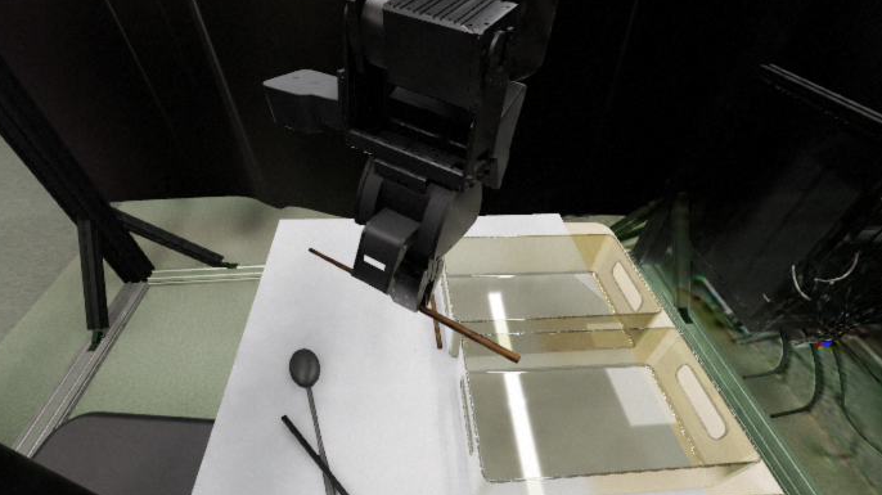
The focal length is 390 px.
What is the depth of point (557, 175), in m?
1.646
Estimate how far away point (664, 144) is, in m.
1.570
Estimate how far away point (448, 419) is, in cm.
43.8
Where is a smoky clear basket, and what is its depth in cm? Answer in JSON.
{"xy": [556, 442], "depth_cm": 42.1}
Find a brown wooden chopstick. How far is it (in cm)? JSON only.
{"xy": [484, 341], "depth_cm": 35.5}
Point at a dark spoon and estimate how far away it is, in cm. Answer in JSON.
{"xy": [304, 367], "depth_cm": 46.9}
